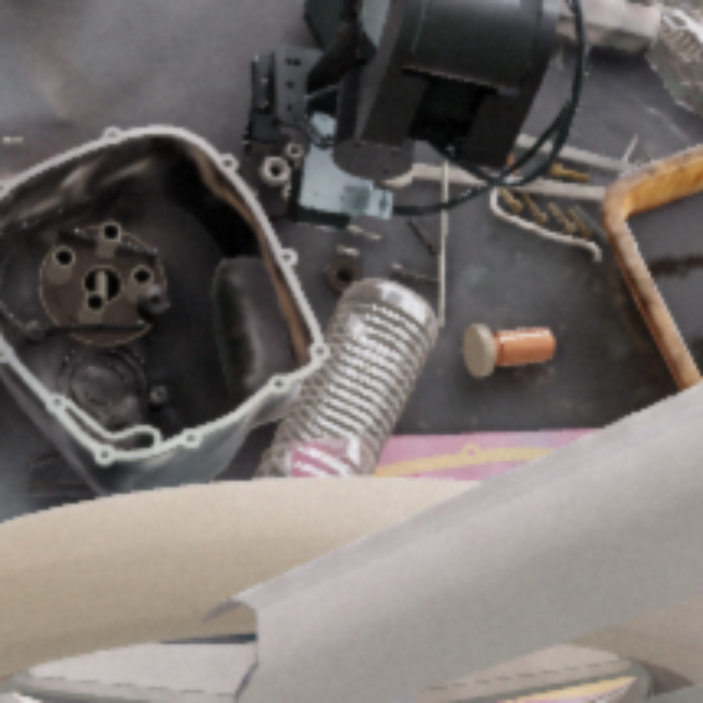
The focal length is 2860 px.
Operator: What is the distance between the camera and the motorcycle seen at column 639, row 570? A rough figure will do. Reply in plain English.
Robot: It's about 1.5 metres away.
Operator: How far away does the engine side cover seen at column 217, row 387 sit from the point where this was shot? A rough figure will do. Reply in plain English.
Robot: It's about 2.1 metres away.
Operator: So how far away from us is the surface at column 622, row 652 in this picture? A rough figure will do. Reply in plain English.
Robot: That's 1.6 metres.
Operator: Is the surface at column 498, row 511 at a shallower depth than the surface at column 145, row 322? Write 1 for yes and 0 for no.
Robot: 1
